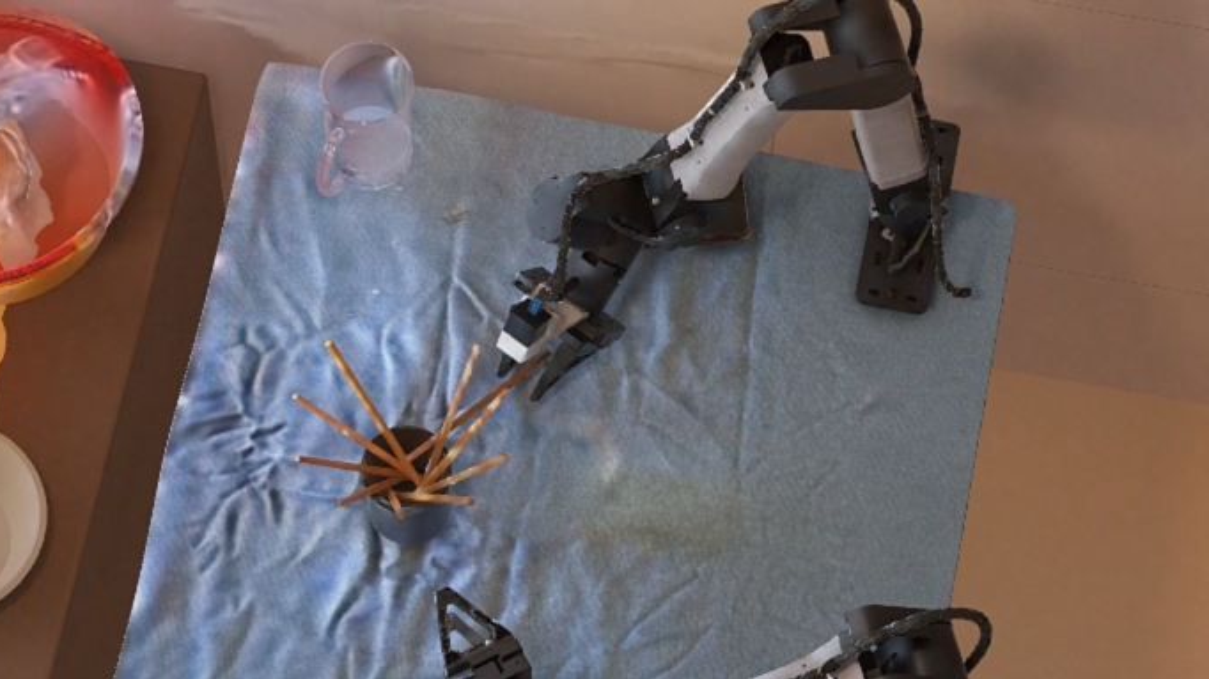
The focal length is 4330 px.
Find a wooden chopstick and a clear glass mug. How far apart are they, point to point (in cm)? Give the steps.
Wooden chopstick: pixel (353, 380), depth ≈ 383.4 cm
Clear glass mug: pixel (378, 80), depth ≈ 405.3 cm
Gap in the image plane ≈ 28.3 cm
Depth gap = 405.3 − 383.4 = 21.9 cm
Straight-line distance = √(gap in the image plane² + depth gap²) = √(28.3² + 21.9²) = 35.8 cm
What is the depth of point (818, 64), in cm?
369.0
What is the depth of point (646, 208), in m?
3.899
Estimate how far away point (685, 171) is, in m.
3.831
